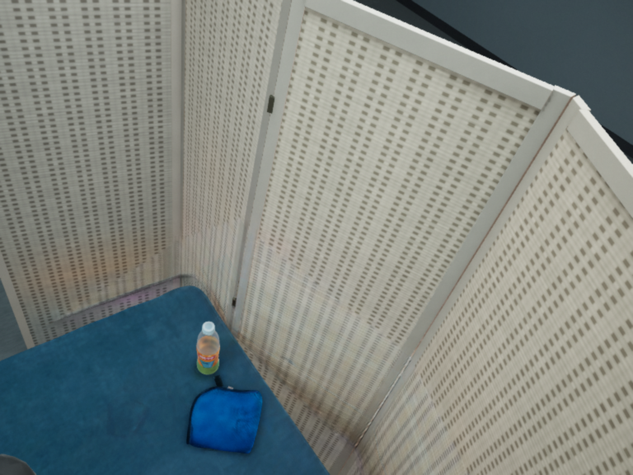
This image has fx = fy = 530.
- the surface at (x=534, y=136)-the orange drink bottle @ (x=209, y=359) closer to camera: surface at (x=534, y=136)
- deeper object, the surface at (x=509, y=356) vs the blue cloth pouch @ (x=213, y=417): blue cloth pouch @ (x=213, y=417)
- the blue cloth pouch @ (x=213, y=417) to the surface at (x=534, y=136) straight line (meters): 1.0
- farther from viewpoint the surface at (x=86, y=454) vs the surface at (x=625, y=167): surface at (x=86, y=454)
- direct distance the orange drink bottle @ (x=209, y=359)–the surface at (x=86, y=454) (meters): 0.3
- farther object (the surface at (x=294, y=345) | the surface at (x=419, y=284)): surface at (x=294, y=345)
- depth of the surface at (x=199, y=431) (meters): 1.3
